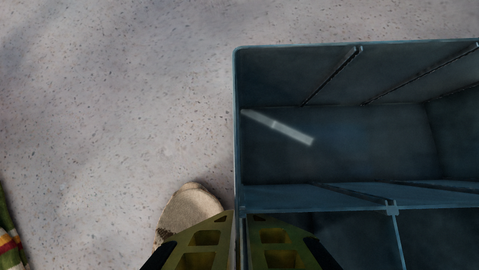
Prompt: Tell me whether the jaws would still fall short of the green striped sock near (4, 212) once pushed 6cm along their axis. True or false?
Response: True.

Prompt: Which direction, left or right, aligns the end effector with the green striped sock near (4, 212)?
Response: Left.

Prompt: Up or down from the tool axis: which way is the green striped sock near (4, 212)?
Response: Down.

